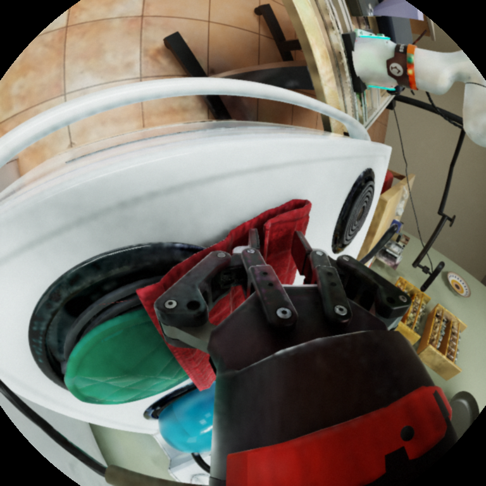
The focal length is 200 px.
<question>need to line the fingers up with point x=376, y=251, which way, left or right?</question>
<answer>Right.</answer>
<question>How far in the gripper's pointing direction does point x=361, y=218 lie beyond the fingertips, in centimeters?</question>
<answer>Around 20.0 cm.</answer>
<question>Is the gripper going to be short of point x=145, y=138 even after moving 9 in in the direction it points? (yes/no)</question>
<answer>No.</answer>
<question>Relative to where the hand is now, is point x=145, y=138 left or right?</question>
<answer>Left.</answer>
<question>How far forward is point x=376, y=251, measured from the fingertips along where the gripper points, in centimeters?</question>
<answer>Around 14.6 cm.</answer>
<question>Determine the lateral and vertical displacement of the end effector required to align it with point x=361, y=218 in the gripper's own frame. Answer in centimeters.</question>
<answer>Right by 22.3 cm, down by 4.3 cm.</answer>
